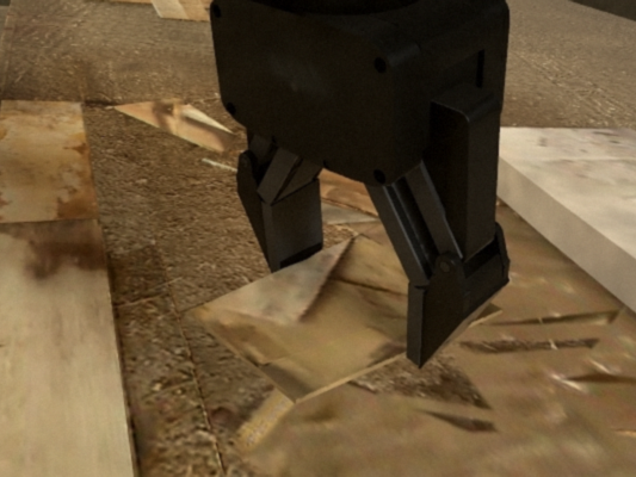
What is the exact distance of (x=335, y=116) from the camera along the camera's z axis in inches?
8.18

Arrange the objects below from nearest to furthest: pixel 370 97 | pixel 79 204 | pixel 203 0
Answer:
1. pixel 370 97
2. pixel 79 204
3. pixel 203 0

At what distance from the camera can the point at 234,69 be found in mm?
234

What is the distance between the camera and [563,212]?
1.531ft

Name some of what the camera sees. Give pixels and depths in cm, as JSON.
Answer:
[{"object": "pale wood strip", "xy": [38, 413], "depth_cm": 27.7}, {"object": "wood scrap", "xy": [323, 332], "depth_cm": 26.6}]

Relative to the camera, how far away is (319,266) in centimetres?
31.0

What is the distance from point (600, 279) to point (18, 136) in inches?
16.55

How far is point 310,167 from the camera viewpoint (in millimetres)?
275

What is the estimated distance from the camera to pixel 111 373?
0.995 ft

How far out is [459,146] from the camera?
20.3 centimetres

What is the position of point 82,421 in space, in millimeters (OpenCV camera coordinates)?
(-91, 71, 276)

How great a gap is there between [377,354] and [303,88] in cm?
10.1

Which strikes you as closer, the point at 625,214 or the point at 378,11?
the point at 378,11

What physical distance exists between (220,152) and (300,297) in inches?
11.42

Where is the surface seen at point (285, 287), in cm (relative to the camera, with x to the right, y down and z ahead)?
(-1.3, 2.0, 29.1)

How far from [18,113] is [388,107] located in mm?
471

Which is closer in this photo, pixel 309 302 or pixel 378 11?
pixel 378 11

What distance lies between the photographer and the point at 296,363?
9.75 inches
